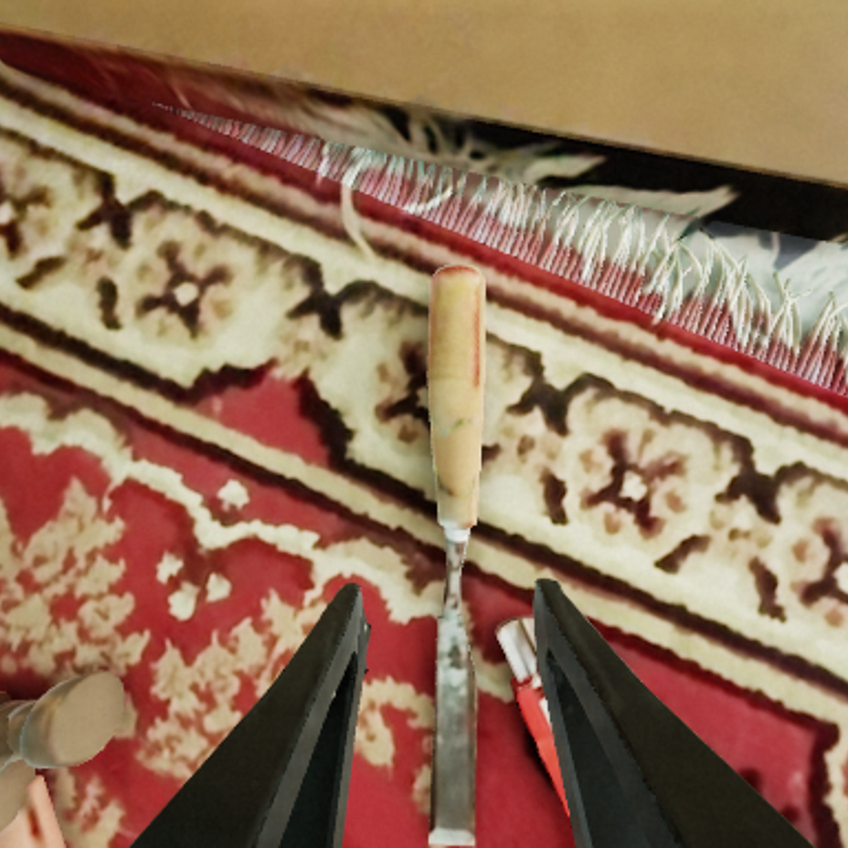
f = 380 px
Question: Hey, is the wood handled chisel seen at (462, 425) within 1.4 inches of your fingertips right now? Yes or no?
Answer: No.

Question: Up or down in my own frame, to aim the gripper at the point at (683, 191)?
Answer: Up.

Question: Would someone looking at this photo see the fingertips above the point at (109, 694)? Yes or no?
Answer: Yes.

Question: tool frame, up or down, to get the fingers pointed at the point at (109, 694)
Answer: Down.

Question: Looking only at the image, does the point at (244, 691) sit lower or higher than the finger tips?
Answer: Lower.

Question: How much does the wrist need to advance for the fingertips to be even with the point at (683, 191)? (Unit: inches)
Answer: About 5.8 inches.

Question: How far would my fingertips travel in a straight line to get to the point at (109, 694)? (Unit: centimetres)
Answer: About 18.4 centimetres.

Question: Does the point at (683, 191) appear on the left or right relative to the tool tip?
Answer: Right.

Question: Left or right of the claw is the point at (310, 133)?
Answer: Left.

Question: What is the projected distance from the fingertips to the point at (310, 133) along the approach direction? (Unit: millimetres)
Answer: About 183 millimetres.

